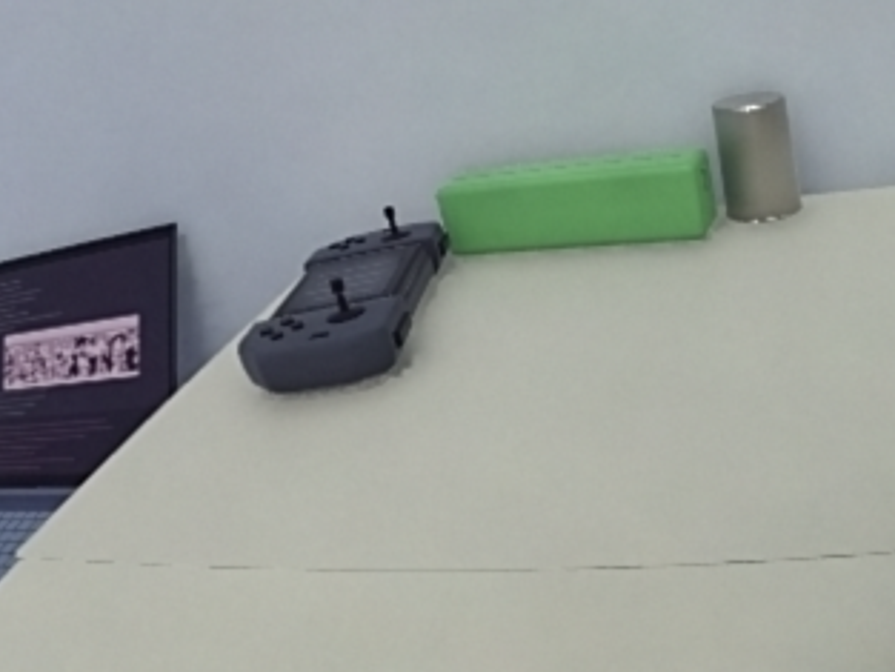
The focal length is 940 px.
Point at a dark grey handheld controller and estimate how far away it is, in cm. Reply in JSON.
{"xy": [330, 336], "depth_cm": 50.4}
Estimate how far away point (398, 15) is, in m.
0.669
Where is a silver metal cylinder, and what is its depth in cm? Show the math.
Position in the image: (764, 187)
Endpoints: (747, 94), (766, 222)
Size in pixels = √((766 - 747)² + (222 - 94)²) = 129 px
True size ≈ 8.6 cm
Distance from the camera = focal length × true size / size in pixels = 940 × 8.6 / 129 = 62.7 cm
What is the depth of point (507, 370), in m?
0.488
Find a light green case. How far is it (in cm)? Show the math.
Position in the image: (576, 204)
Endpoints: (440, 218), (714, 191)
Size in pixels = √((714 - 440)² + (218 - 191)²) = 275 px
True size ≈ 19.5 cm
Distance from the camera = focal length × true size / size in pixels = 940 × 19.5 / 275 = 66.7 cm
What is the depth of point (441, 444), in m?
0.431
